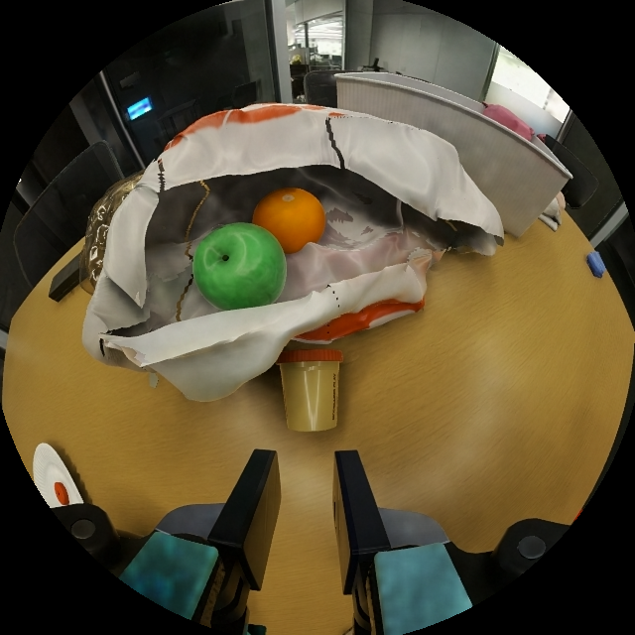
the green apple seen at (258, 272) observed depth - 15.2 cm
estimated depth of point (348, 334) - 20.0 cm
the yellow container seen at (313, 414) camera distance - 14.0 cm
